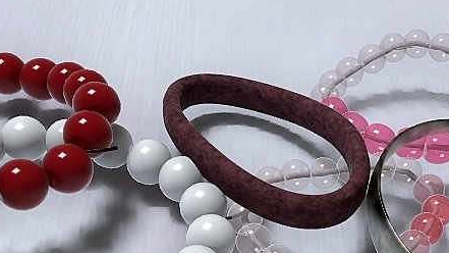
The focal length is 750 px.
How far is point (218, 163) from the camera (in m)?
0.158
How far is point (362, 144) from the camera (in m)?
0.167
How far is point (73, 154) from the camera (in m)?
0.149
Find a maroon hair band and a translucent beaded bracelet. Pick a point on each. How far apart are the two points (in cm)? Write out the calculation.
Maroon hair band: pixel (334, 213), depth ≈ 15.7 cm
Translucent beaded bracelet: pixel (253, 248), depth ≈ 15.5 cm
Gap across the image ≈ 1.8 cm
Depth gap = 15.7 - 15.5 = 0.2 cm
Straight-line distance = √(gap across the image² + depth gap²) = √(1.8² + 0.2²) = 1.8 cm
